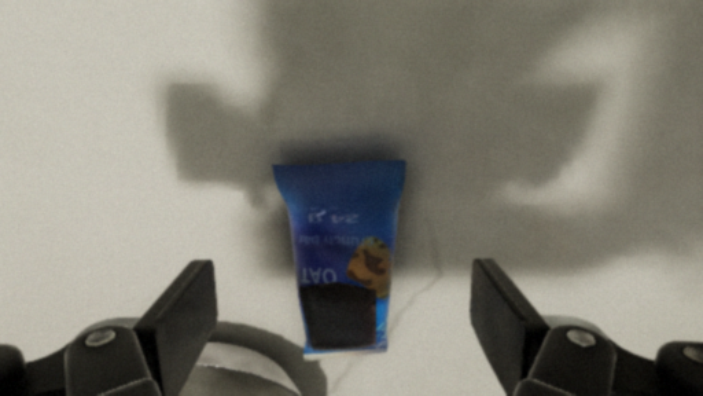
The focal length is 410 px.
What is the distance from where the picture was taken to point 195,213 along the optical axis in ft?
0.595

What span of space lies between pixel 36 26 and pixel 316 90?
0.092 metres

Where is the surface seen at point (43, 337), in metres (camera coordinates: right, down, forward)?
(-0.181, 0.082, 0.240)

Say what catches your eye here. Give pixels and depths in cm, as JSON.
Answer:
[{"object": "blue packet", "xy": [361, 197], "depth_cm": 16.2}]

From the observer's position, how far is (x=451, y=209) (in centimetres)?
17.9

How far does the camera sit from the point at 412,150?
161 millimetres

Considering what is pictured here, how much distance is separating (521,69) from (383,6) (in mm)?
52

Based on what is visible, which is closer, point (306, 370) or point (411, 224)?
point (411, 224)

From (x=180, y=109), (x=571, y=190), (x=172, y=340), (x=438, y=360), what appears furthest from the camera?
(x=438, y=360)

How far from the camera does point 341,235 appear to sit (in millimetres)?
172

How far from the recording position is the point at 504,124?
0.504ft

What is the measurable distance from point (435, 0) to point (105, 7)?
0.342 feet

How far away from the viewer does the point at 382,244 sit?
6.94 inches

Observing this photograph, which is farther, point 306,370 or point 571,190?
point 306,370

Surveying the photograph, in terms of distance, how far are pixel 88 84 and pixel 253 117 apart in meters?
0.058

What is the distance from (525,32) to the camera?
13.3 cm

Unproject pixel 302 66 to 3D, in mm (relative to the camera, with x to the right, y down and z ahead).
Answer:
(-17, -45, 140)

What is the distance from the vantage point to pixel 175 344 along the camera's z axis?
0.095 meters
